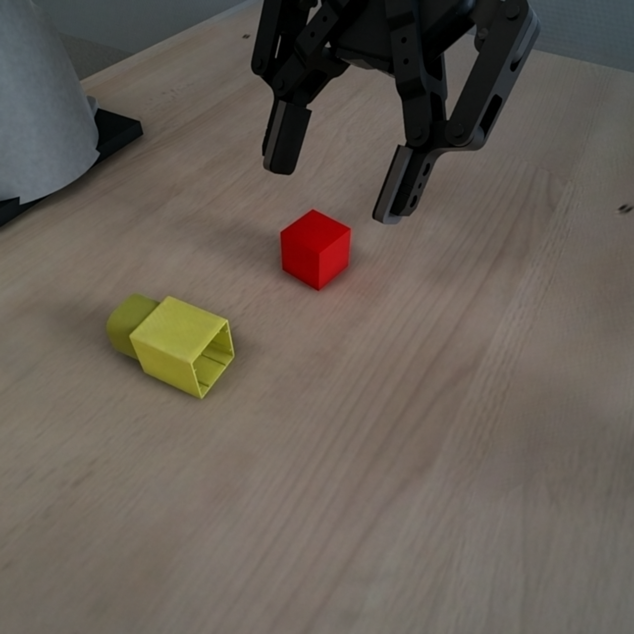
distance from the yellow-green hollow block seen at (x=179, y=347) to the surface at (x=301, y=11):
0.191 meters
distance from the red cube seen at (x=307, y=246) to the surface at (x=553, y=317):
0.148 meters
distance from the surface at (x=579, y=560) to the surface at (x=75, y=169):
0.385 meters
